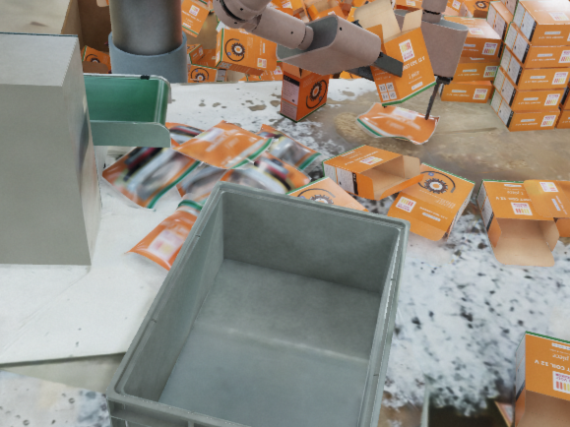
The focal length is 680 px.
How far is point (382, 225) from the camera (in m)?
1.00
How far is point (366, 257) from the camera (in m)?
1.04
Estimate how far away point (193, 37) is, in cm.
285.6
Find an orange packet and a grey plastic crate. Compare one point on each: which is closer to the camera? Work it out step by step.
Orange packet: pixel (388, 127), depth ≈ 138.8 cm
Grey plastic crate: pixel (292, 381), depth ≈ 95.0 cm
Compare the depths: 95.0 < 138.8
Answer: grey plastic crate
